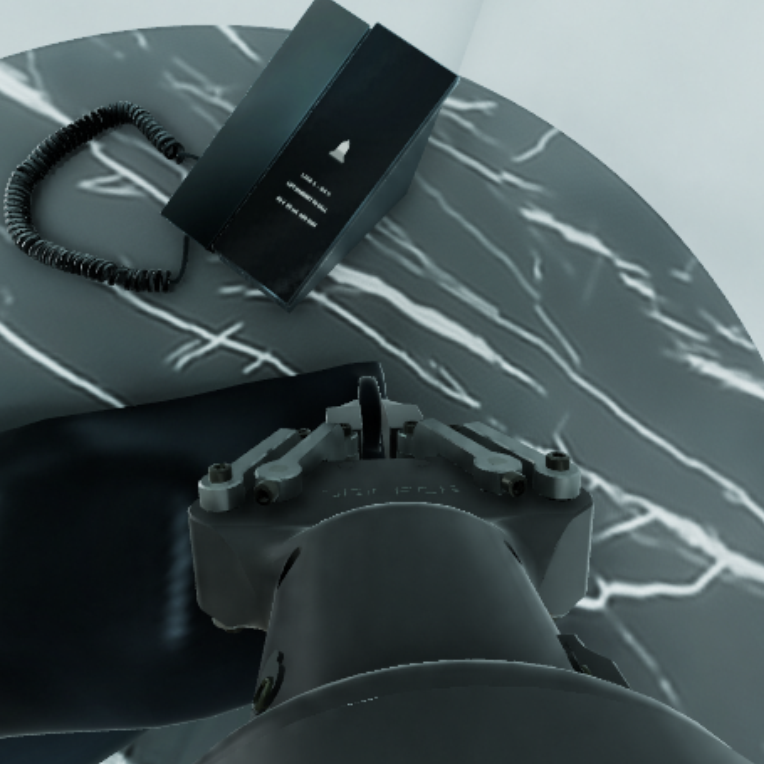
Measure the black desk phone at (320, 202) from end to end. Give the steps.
True size ≈ 19.5 cm
Endpoints: (258, 288), (429, 55)
Size in the image = √((429 − 258)² + (288 − 55)²) = 289 px
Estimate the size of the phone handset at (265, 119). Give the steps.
True size ≈ 18.9 cm
Endpoints: (186, 233), (344, 8)
Size in the image = √((344 − 186)² + (233 − 8)²) = 275 px
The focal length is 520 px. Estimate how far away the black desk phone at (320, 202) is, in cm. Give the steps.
Depth = focal length × true size ÷ size in the image = 520 × 19.5 ÷ 289 = 35.1 cm
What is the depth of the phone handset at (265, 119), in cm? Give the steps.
Depth = focal length × true size ÷ size in the image = 520 × 18.9 ÷ 275 = 35.7 cm
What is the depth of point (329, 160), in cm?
36.0
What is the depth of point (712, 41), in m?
0.579
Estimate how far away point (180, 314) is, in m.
0.375
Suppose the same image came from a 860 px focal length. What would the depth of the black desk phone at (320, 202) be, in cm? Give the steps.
Depth = focal length × true size ÷ size in the image = 860 × 19.5 ÷ 289 = 58.0 cm
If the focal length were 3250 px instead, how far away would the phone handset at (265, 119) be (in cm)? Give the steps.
Depth = focal length × true size ÷ size in the image = 3250 × 18.9 ÷ 275 = 223.4 cm
